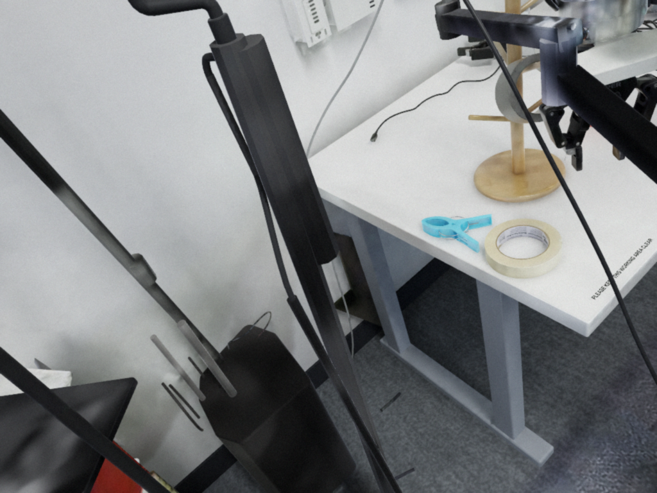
(1) How far does the beige tape located at x=522, y=226 lie from the point of view of this shot in m? Format: JSON
Solution: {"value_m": 0.811}
(2) Which of the blue clamp located at x=455, y=228 or the spot at pixel x=136, y=364 is the shorter distance from the camera? Format: JSON
Solution: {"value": "blue clamp located at x=455, y=228"}
(3) which of the wooden holder located at x=529, y=181 and the spot at pixel x=35, y=465 does the camera see from farther away
Format: JSON
Solution: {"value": "wooden holder located at x=529, y=181"}
